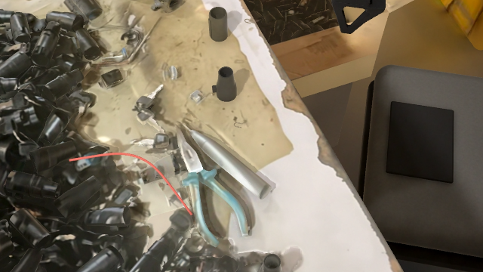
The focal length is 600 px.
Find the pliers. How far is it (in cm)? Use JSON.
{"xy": [206, 177], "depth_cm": 67.3}
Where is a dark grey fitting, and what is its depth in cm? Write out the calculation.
Location: (229, 90)
Edge pixels: (224, 66), (224, 102)
Span in pixels = 102 - 66 = 36 px
Physical span ~ 4.6 cm
Depth = focal length * physical span / span in pixels = 600 * 4.6 / 36 = 76.7 cm
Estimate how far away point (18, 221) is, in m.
0.599
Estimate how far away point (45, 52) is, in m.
0.737
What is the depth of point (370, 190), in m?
1.353
